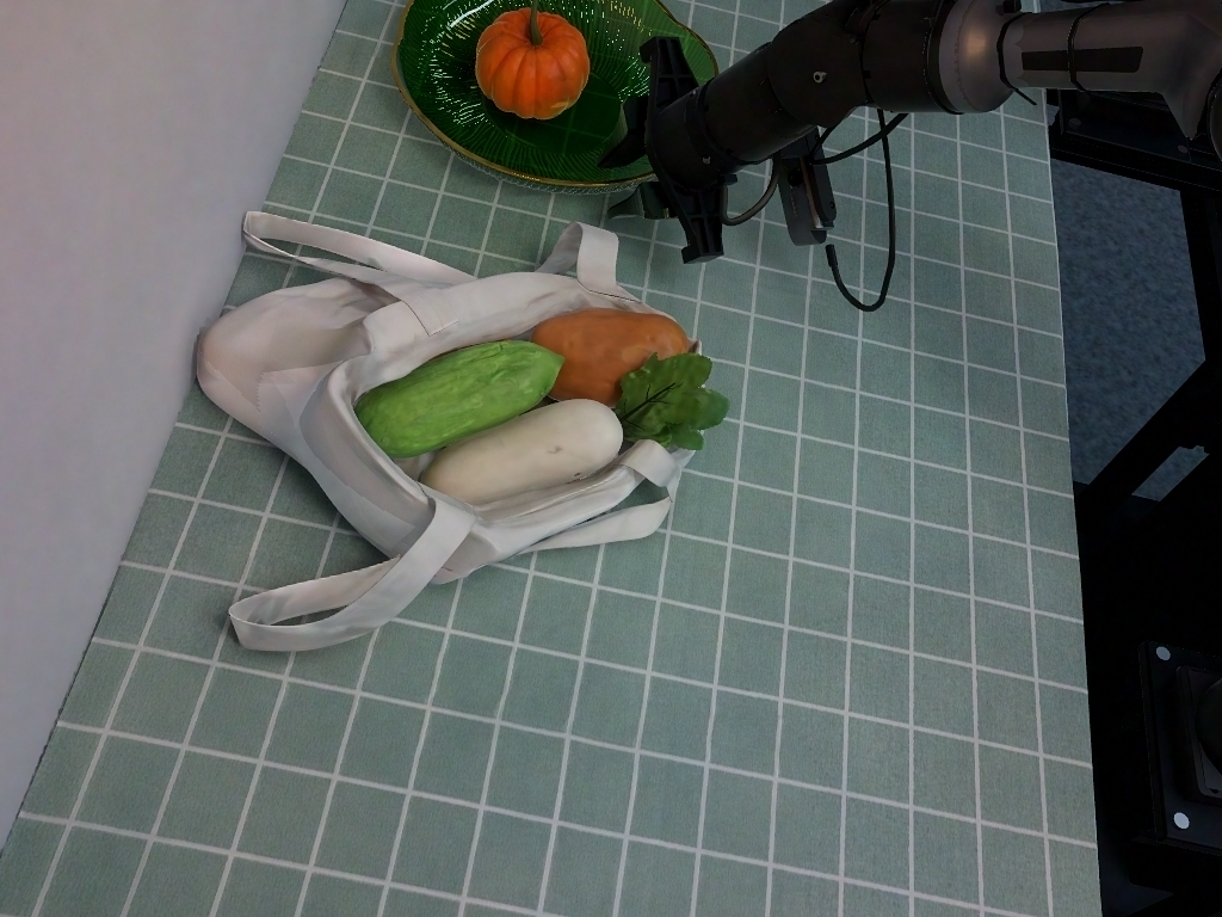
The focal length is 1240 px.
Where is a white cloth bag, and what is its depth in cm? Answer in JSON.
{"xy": [265, 374], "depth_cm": 72.1}
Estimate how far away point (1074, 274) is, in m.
2.070
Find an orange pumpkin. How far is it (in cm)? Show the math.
Location: (537, 44)
Endpoints: (490, 25), (574, 102)
Apparent span = sqrt((574 - 490)^2 + (102 - 25)^2) = 114 px
Physical span ≈ 8.2 cm
Depth = focal length * physical span / apparent span = 1240 * 8.2 / 114 = 89.2 cm
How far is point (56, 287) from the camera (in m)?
0.524
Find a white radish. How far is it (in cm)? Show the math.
Location: (544, 459)
Endpoints: (429, 462), (715, 391)
Apparent span = sqrt((715 - 429)^2 + (462 - 391)^2) = 295 px
Physical span ≈ 17.5 cm
Depth = focal length * physical span / apparent span = 1240 * 17.5 / 295 = 73.6 cm
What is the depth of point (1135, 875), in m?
1.216
